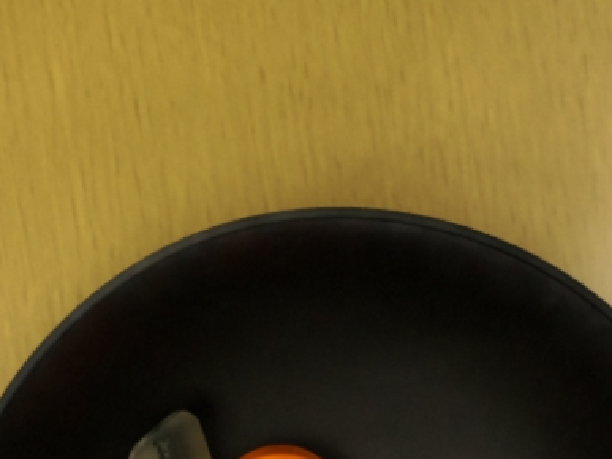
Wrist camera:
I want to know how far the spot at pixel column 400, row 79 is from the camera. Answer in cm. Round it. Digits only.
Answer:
28
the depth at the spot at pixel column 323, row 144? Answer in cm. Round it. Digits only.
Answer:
28
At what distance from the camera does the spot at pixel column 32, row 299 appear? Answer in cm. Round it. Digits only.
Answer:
28
